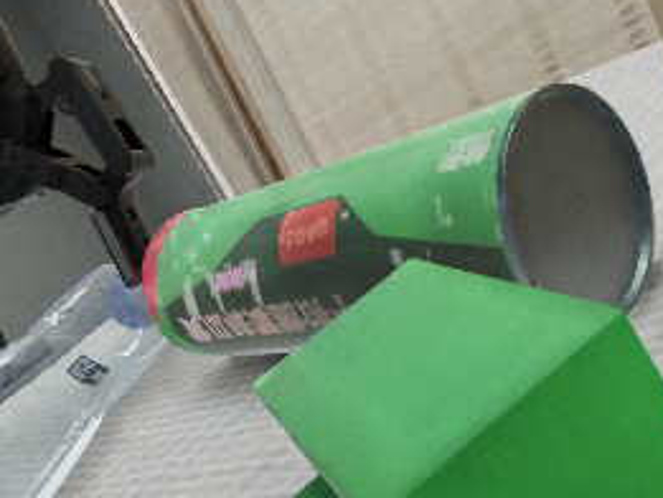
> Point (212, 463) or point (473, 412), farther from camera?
point (212, 463)
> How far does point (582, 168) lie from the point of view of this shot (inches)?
9.3 inches
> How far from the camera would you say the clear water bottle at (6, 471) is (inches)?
11.1 inches
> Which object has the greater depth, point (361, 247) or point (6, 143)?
point (6, 143)
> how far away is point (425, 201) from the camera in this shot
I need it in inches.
9.1 inches
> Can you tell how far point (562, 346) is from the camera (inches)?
3.8 inches
